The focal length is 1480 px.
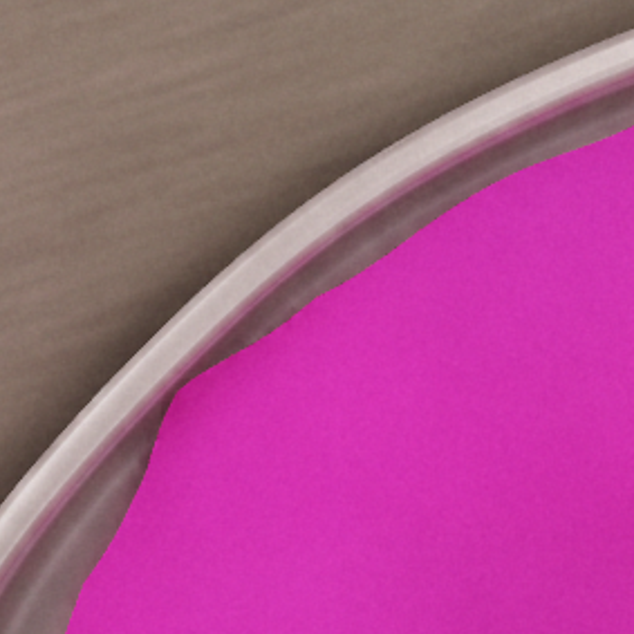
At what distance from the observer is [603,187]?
0.195 m

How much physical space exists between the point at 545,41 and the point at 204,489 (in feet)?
0.244

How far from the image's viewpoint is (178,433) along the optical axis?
19.2 centimetres

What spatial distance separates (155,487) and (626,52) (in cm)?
8.0

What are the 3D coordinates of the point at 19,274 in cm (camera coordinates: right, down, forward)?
(-4.0, -0.6, 19.6)

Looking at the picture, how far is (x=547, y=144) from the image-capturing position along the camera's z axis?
197mm

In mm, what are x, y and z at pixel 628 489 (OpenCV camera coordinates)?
(40, 22, 197)

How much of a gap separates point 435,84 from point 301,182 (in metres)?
0.022

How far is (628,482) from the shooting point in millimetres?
197

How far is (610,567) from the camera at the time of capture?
19.8cm

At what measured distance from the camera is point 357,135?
19.8 centimetres

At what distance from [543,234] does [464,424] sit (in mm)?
27

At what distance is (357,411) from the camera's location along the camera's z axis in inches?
7.67

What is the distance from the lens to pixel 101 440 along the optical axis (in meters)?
0.177

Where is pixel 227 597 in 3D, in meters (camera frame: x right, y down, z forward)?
(-0.012, 0.036, 0.195)

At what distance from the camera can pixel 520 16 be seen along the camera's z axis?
19.9 centimetres
